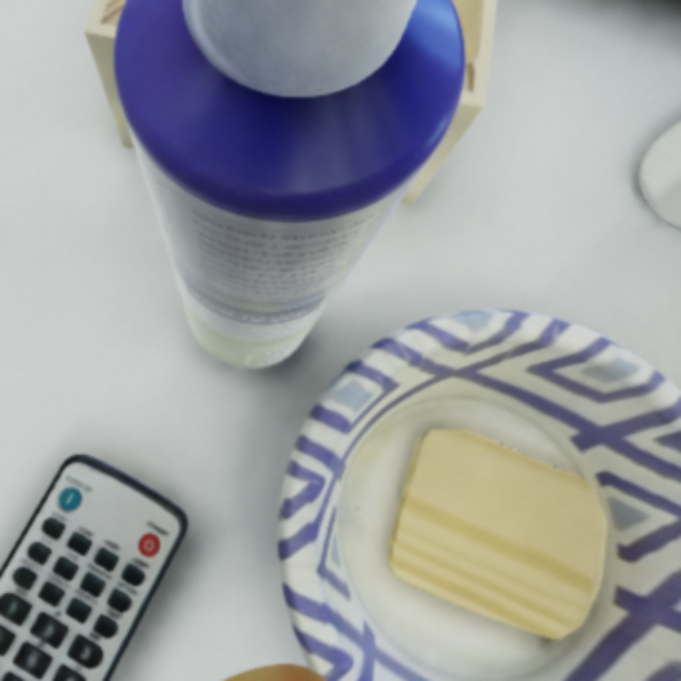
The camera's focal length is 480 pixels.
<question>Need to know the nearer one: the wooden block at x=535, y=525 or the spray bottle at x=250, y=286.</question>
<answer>It's the spray bottle.</answer>
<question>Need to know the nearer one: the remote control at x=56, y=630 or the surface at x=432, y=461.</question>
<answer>It's the remote control at x=56, y=630.</answer>
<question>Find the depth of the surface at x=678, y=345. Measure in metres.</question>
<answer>Depth: 0.240m.</answer>
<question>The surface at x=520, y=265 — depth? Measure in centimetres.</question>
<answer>The depth is 23.1cm.</answer>
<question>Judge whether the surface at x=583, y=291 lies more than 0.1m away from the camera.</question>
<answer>yes</answer>
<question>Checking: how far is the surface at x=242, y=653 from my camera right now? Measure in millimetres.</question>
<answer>Somewhere near 169mm.</answer>
